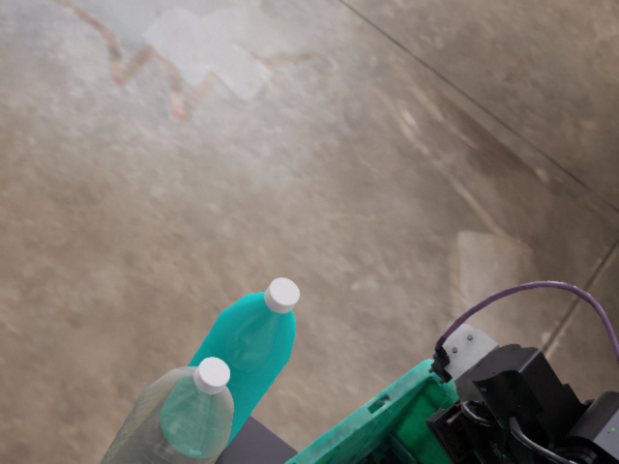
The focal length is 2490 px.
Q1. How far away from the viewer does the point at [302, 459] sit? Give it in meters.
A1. approx. 2.43 metres

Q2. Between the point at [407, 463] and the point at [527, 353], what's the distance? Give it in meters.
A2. approx. 0.37 metres

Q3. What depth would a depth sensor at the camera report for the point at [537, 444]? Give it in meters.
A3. approx. 2.32 metres

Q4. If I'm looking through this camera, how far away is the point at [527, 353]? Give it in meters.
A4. approx. 2.30 metres

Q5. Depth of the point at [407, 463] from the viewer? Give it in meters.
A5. approx. 2.63 metres

